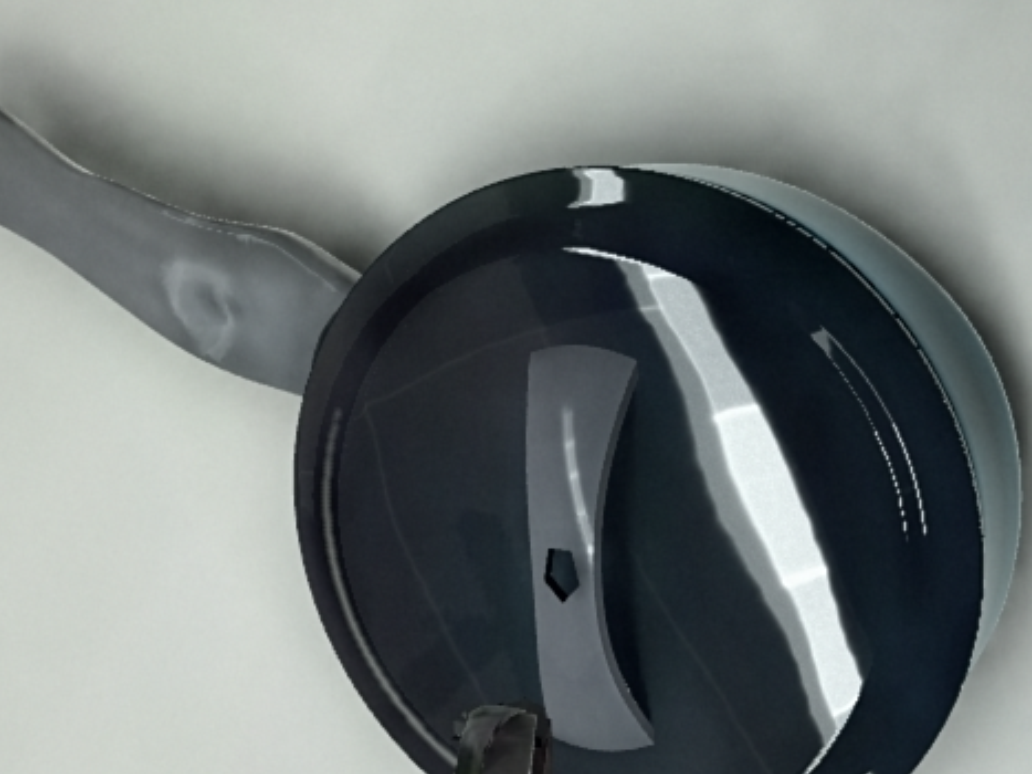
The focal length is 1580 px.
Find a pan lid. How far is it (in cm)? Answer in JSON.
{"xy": [518, 492], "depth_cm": 23.9}
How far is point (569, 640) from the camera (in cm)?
23.3
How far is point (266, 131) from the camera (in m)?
0.283
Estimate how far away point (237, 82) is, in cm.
28.3
